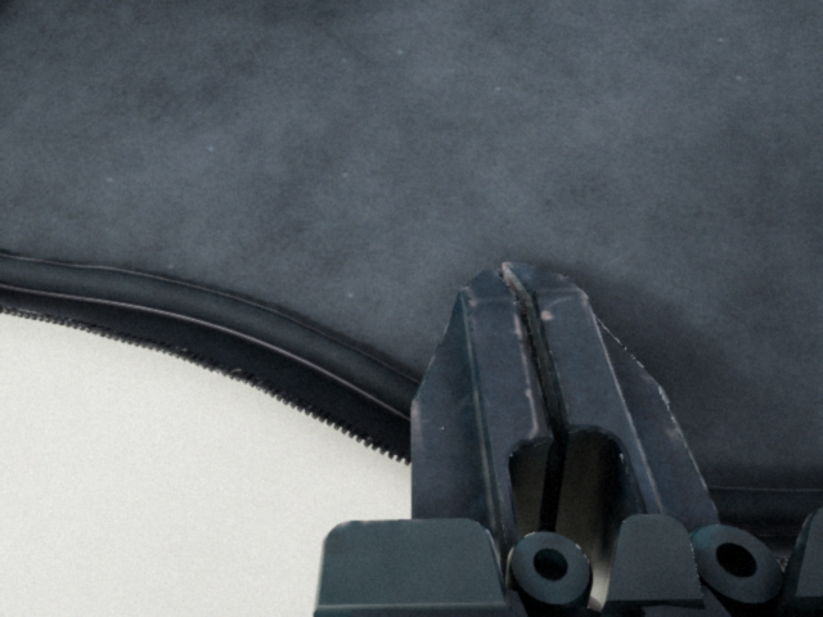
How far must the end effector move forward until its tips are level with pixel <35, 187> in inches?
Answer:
1.3
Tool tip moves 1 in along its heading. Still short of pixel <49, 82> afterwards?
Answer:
yep
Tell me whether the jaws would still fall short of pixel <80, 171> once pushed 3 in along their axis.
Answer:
nope
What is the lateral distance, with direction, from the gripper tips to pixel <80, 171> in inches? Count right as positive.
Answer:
-3.8
